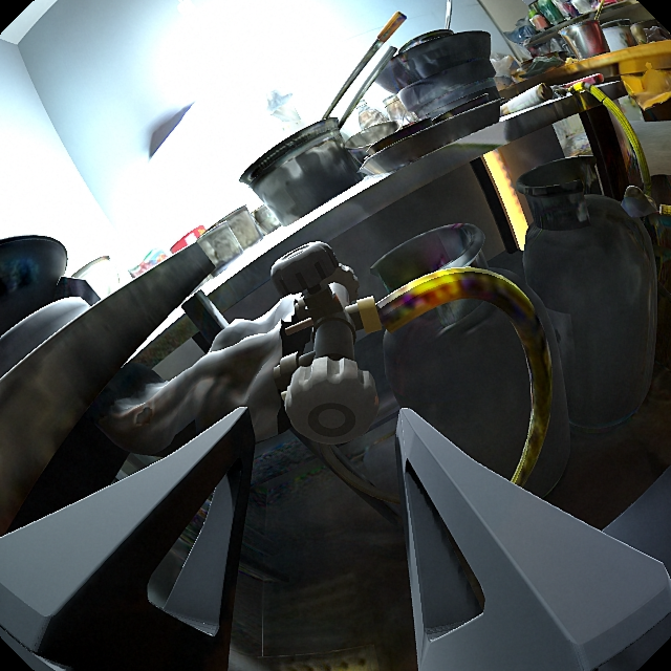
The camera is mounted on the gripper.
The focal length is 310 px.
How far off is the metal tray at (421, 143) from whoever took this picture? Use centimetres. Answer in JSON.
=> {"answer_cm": 35.8}
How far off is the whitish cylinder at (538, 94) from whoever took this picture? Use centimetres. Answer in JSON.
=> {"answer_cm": 31.5}
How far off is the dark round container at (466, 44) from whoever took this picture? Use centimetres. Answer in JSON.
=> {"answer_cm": 41.7}
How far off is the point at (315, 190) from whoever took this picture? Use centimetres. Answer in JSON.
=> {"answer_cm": 57.6}
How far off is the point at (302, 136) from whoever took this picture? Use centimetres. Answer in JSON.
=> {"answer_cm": 51.4}
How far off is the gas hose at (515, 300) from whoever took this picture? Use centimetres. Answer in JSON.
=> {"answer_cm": 13.0}
